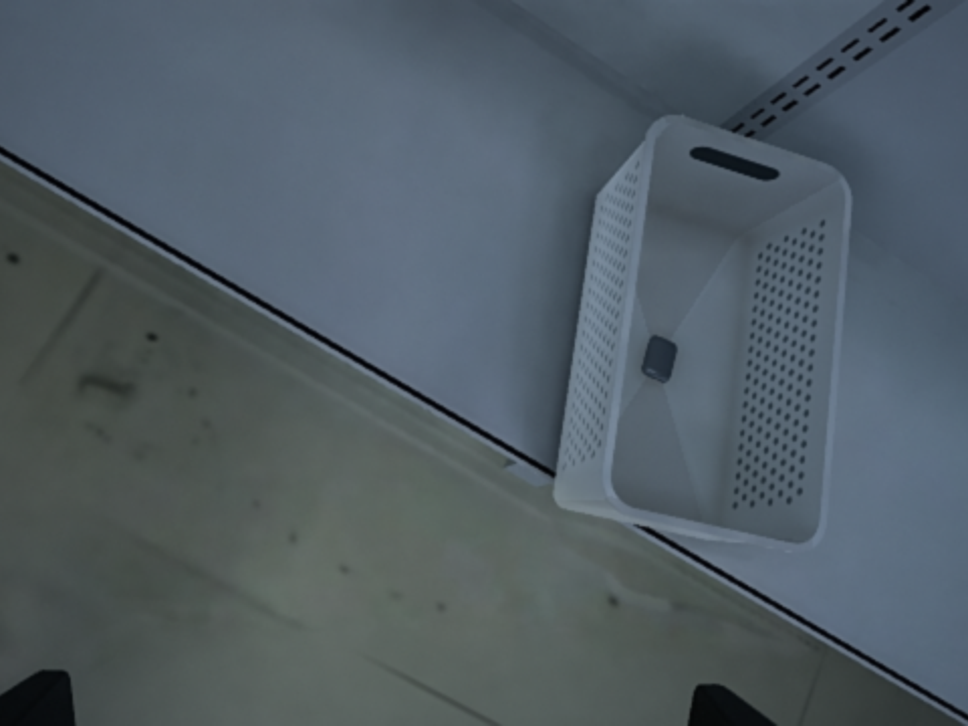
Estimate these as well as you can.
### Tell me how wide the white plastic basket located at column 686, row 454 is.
About 16.6cm.

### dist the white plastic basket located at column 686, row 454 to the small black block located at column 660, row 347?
About 7.5cm.

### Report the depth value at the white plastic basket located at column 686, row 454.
About 73.9cm.

